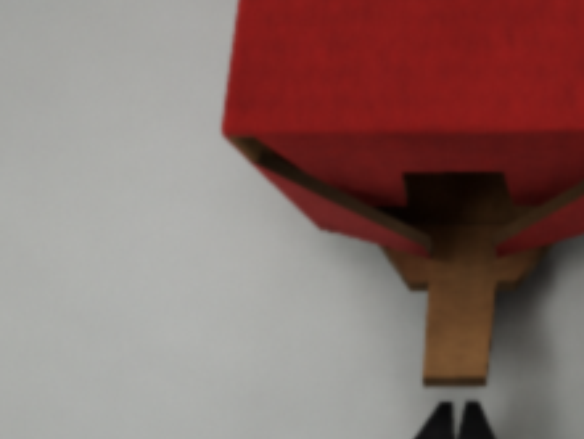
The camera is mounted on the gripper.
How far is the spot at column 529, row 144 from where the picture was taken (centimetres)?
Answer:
~11.1 centimetres
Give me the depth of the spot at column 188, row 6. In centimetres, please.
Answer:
~20.9 centimetres
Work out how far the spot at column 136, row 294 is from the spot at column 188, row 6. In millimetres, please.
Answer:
~78 millimetres
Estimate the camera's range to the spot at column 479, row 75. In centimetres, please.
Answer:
~11.1 centimetres
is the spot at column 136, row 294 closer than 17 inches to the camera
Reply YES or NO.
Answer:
YES
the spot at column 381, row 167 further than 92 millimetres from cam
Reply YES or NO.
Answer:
YES
